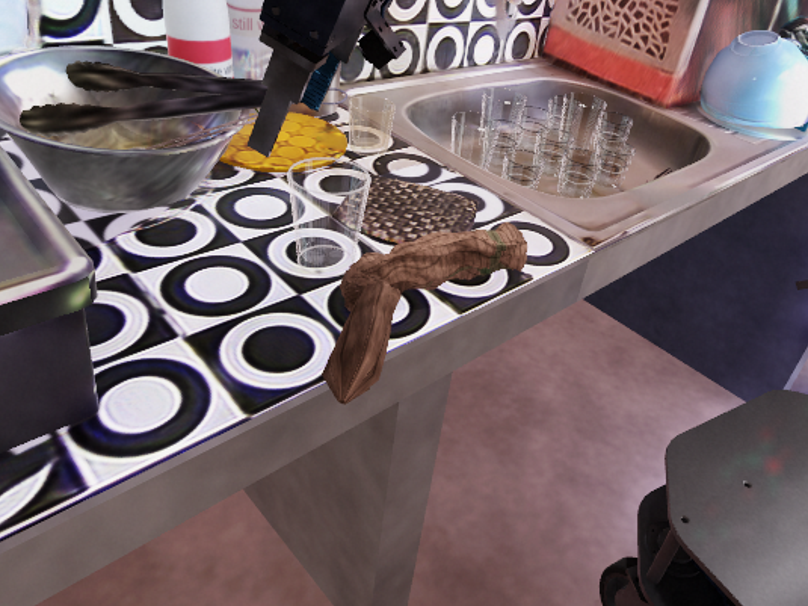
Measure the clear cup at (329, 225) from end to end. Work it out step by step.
Physical span ~ 10.7 cm
Edges: (329, 157), (329, 276)
Apparent span = 276 - 157 = 119 px
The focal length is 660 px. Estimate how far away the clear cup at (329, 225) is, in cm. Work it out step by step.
Depth = focal length * physical span / apparent span = 660 * 10.7 / 119 = 59.3 cm
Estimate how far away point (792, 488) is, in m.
0.983
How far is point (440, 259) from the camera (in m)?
0.562
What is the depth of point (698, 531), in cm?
89.6
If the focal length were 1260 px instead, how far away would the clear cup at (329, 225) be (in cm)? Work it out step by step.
Depth = focal length * physical span / apparent span = 1260 * 10.7 / 119 = 113.3 cm
